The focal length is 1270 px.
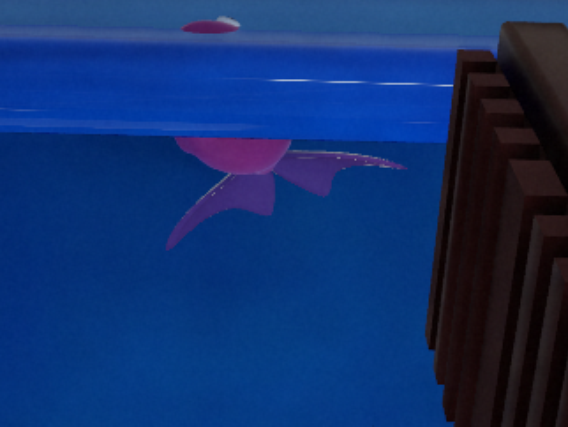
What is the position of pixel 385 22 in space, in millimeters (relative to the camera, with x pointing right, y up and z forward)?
(14, 26, 176)

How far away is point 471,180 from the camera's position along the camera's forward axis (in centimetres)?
7.1

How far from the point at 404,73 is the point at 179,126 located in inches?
0.85

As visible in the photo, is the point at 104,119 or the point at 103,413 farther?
the point at 103,413

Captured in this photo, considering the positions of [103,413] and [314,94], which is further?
[103,413]

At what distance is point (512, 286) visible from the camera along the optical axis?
2.39 inches

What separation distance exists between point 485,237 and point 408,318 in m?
0.161

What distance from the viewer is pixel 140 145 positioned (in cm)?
21.0

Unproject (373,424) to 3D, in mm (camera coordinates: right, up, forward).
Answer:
(17, -39, 236)

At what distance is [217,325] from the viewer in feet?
0.740

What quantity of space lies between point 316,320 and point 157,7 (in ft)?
0.231

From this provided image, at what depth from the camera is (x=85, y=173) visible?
0.212 m

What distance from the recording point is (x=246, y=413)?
9.22 inches

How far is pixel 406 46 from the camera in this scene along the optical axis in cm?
12.0

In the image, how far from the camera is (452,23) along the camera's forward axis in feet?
0.579

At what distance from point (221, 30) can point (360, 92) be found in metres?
0.054
